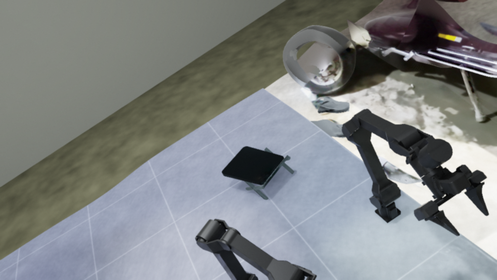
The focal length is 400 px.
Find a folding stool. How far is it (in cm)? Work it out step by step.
Location: (247, 170)
Endpoints: (246, 190), (270, 151)
Size in the image = sqrt((270 - 246)^2 + (190 - 151)^2) = 46 px
Actual size ≈ 20.2 cm
Distance = focal length * actual size / size in the image = 400 * 20.2 / 46 = 175.7 cm
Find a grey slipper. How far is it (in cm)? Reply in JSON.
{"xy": [329, 108], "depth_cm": 223.1}
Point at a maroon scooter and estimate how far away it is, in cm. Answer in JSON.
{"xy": [442, 40], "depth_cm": 186.9}
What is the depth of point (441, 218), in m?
0.947
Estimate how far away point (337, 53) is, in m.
2.212
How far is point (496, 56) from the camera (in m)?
1.659
